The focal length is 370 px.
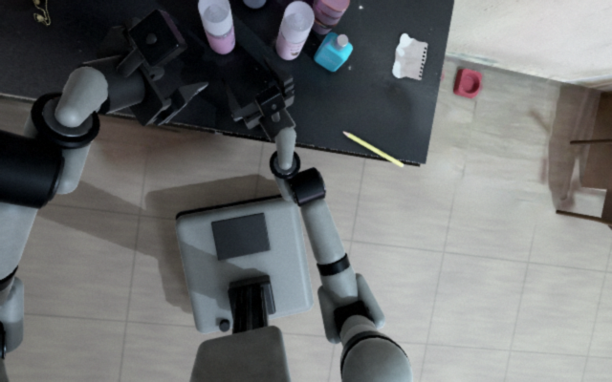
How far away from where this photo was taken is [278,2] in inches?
29.74

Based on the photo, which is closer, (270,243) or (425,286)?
(270,243)

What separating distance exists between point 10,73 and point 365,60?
69.6cm

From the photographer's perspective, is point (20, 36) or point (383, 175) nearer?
point (20, 36)

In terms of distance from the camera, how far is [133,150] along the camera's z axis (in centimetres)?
149.7

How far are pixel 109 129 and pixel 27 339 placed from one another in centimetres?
92.6

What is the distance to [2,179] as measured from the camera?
0.310 metres

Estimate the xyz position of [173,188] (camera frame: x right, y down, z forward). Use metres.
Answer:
(-0.554, -0.010, 1.536)

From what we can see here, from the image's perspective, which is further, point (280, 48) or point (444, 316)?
point (444, 316)

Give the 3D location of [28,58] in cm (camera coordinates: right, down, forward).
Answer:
(-52.6, -25.1, 69.5)

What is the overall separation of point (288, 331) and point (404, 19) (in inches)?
53.97

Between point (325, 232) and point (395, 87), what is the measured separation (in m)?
0.367

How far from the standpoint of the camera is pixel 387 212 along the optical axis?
1691 millimetres

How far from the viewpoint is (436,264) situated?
175.3 cm

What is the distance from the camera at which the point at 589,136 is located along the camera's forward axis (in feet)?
5.954

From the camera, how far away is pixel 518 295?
183.9 cm

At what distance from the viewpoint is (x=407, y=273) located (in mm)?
1735
